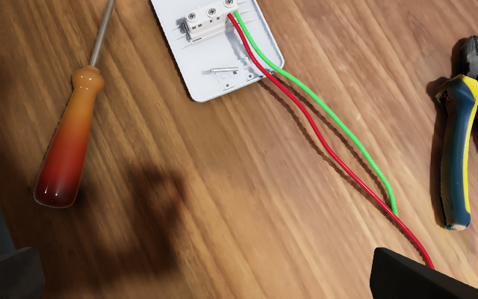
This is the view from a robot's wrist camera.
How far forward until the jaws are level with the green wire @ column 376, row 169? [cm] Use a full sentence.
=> Looking down the gripper's axis, the fingertips are behind the green wire @ column 376, row 169 by 15.3 cm.
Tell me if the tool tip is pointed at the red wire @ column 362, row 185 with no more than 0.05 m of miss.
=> No.
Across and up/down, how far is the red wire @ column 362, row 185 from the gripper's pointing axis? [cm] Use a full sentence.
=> Aligning the claw with the red wire @ column 362, row 185 in the gripper's own frame takes 10.2 cm right and 4.5 cm down.
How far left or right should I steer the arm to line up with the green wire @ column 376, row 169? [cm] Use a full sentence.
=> I need to move sideways to line up with the green wire @ column 376, row 169, and the move is 11.4 cm right.
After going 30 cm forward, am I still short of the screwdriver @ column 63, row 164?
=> No.
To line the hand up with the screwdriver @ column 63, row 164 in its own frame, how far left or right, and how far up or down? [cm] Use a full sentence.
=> The in-plane displacement from the gripper axis to the screwdriver @ column 63, row 164 amounts to 11.6 cm left and 2.7 cm down.
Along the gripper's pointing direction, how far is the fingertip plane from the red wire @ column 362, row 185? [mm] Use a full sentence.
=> The fingertips would come level with the red wire @ column 362, row 185 after a forward move of 147 mm.
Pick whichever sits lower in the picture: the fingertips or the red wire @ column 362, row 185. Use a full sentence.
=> The fingertips are lower in the picture.
